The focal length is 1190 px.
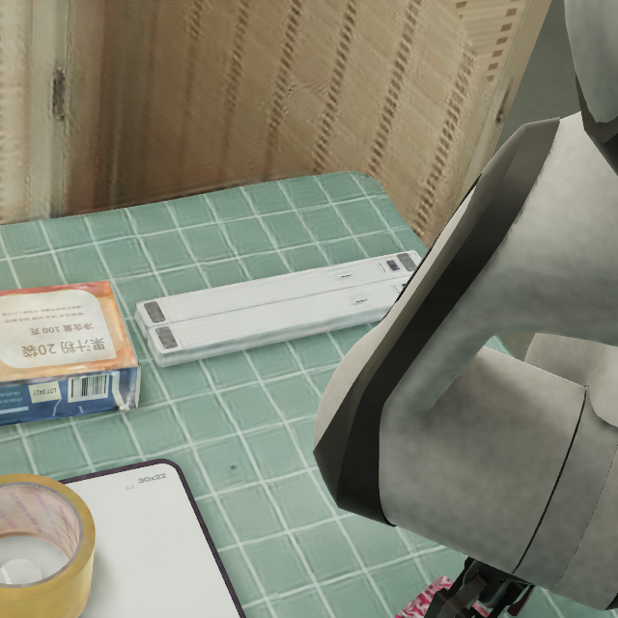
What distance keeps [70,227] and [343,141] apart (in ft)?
0.99

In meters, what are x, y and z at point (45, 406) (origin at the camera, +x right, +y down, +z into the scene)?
(-0.194, 0.072, 0.878)

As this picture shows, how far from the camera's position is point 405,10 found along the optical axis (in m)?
1.11

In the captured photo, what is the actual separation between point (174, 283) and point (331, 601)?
0.33 metres

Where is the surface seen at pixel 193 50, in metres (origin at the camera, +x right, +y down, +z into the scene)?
(-0.100, -0.224, 1.032)

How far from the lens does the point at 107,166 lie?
1.08 metres

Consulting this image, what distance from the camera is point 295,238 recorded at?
3.606ft

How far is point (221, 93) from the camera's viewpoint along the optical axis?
1.08 m

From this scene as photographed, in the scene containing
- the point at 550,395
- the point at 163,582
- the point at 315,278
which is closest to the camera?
the point at 550,395

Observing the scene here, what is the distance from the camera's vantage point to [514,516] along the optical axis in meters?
0.52

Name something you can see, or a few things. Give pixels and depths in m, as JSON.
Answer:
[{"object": "long white bar", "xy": [282, 314], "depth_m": 0.994}]

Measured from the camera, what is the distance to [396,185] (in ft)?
4.24

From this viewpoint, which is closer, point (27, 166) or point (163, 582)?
point (163, 582)

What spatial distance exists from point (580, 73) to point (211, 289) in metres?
0.81

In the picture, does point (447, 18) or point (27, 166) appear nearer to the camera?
point (27, 166)

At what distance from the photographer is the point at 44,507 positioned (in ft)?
2.56

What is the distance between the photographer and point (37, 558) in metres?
0.80

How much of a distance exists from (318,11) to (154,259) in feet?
0.87
